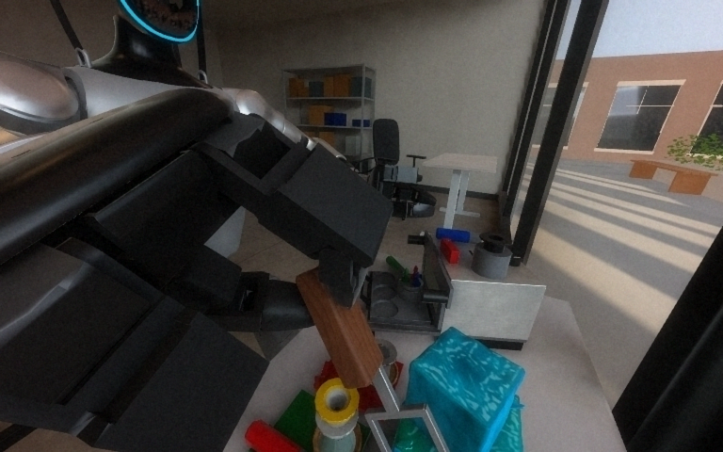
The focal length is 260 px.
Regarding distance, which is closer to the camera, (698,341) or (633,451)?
(698,341)

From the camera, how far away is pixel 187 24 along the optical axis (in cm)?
33.3

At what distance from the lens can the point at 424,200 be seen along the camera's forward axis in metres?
0.470

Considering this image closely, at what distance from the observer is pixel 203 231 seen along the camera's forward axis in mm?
76

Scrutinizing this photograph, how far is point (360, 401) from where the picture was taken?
29.6 cm

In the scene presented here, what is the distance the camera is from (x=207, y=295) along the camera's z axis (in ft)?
0.356

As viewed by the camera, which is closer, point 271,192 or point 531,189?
point 271,192

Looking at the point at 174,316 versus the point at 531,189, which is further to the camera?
the point at 531,189

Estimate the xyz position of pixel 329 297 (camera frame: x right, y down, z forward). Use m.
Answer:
(-0.015, 0.033, 0.119)

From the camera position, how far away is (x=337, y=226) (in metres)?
0.074

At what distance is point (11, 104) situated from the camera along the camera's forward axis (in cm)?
21.7

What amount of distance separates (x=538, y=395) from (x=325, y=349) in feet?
0.913

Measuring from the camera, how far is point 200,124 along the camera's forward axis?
0.065m

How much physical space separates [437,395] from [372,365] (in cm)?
7.8

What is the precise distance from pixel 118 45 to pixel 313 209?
0.446 meters

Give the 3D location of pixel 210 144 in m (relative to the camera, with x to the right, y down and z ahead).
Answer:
(-0.042, -0.022, 0.070)
